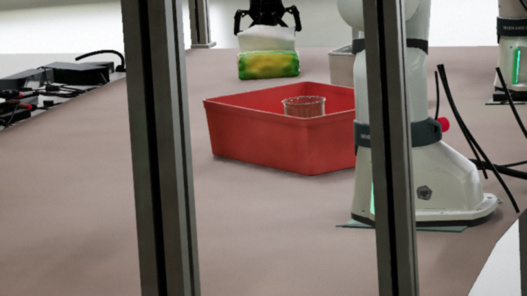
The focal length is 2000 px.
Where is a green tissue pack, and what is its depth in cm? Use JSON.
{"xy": [260, 65], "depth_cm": 441.2}
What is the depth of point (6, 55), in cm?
514.0
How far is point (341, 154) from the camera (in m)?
3.401
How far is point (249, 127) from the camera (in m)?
3.485
